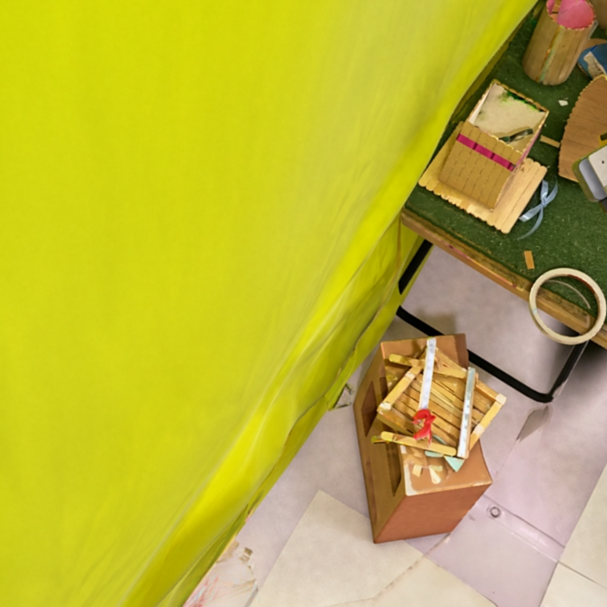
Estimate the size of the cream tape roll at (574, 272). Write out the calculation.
Actual size ≈ 9.3 cm
Edges: (539, 278), (595, 334)
Size in pixels = √((595 - 539)² + (334 - 278)²) = 79 px
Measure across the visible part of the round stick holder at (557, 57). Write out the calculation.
Actual size ≈ 6.6 cm
Edges: (534, 29), (582, 49)
Size in pixels = √((582 - 534)² + (49 - 29)²) = 52 px
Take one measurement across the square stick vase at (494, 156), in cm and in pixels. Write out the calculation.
Actual size ≈ 15.5 cm
Edges: (462, 208), (531, 98)
Size in pixels = √((531 - 462)² + (208 - 98)²) = 130 px
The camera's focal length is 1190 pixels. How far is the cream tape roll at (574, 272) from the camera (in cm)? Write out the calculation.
Distance from the camera = focal length · actual size / size in pixels = 1190 · 9.3 / 79 = 140.1 cm
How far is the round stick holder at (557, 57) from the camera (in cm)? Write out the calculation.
Distance from the camera = focal length · actual size / size in pixels = 1190 · 6.6 / 52 = 151.0 cm
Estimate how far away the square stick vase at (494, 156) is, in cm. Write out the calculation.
Distance from the camera = focal length · actual size / size in pixels = 1190 · 15.5 / 130 = 141.9 cm
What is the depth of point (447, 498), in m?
1.388
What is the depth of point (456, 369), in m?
1.411
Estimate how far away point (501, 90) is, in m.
1.391
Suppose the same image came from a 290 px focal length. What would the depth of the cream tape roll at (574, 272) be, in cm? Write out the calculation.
Distance from the camera = focal length · actual size / size in pixels = 290 · 9.3 / 79 = 34.1 cm
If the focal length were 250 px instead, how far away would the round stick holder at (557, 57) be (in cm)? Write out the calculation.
Distance from the camera = focal length · actual size / size in pixels = 250 · 6.6 / 52 = 31.7 cm
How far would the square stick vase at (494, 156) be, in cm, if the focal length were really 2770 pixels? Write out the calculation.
Distance from the camera = focal length · actual size / size in pixels = 2770 · 15.5 / 130 = 330.3 cm
